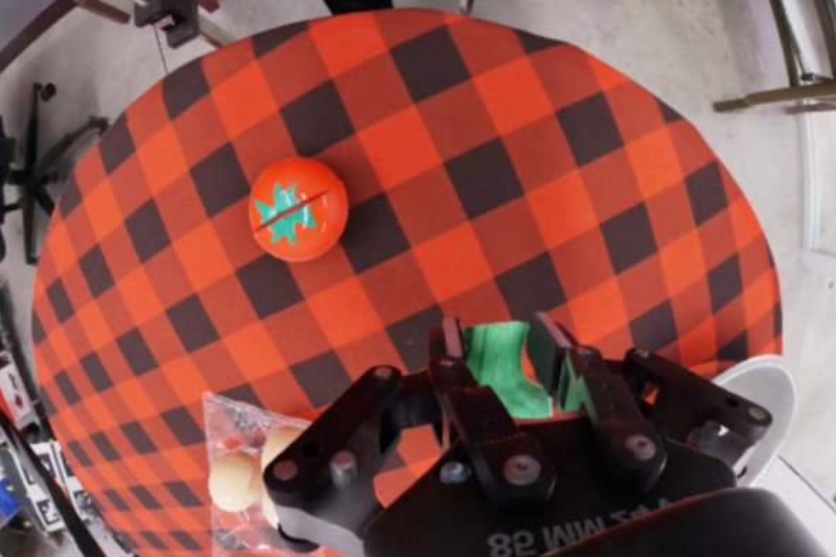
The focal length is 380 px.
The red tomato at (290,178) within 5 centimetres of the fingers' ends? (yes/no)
no
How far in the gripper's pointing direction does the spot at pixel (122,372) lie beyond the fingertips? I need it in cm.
For the fingertips to be even with the spot at pixel (122,372), the arm must advance 8.4 centimetres.
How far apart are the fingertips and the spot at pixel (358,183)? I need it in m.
Straight-line range from the fingertips to the spot at pixel (358,183): 0.126 metres.
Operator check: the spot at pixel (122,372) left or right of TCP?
To reach the spot at pixel (122,372), the hand has to go left.
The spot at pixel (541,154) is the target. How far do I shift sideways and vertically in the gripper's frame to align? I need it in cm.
In gripper coordinates, pointing the fingers straight at the spot at pixel (541,154) calls for a shift of 4.5 centimetres right and 8.2 centimetres up.
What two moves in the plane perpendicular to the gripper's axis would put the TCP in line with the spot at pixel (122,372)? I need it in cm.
The alignment correction needed for the spot at pixel (122,372) in the gripper's own frame is 30.6 centimetres left and 10.1 centimetres down.
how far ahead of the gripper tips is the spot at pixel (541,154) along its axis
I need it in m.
Along the gripper's pointing direction, the spot at pixel (541,154) lies ahead of the fingertips by 0.082 metres.
